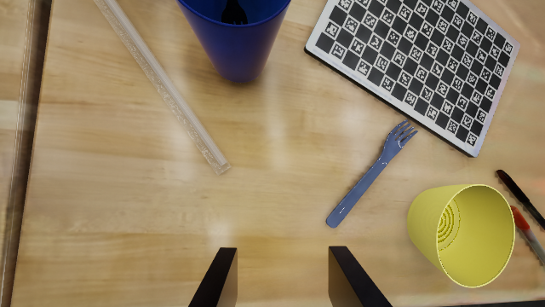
larger camera distance pixel x=375, y=174 or the red-capped pen at pixel x=537, y=250:
the red-capped pen at pixel x=537, y=250
larger camera distance the black pen at pixel x=535, y=213 or the clear plastic strip at pixel x=200, y=136:
the black pen
larger camera distance the checkered board at pixel x=463, y=49 or pixel x=283, y=153:
the checkered board at pixel x=463, y=49
lens-to-fork at pixel x=340, y=212 distance:
204 millimetres
pixel x=283, y=220 camera depth:
196 millimetres
